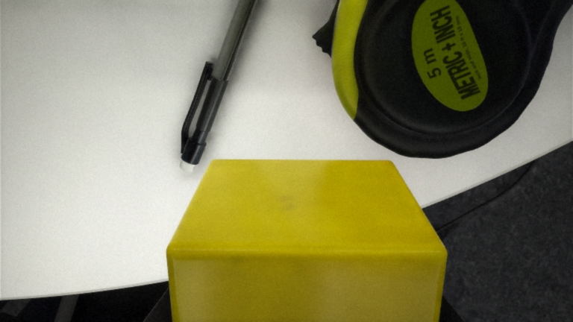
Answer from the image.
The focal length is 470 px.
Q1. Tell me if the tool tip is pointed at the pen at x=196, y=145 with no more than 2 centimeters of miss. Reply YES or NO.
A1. NO.

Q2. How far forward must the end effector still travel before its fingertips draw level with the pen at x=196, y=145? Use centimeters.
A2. 9.2 centimeters.

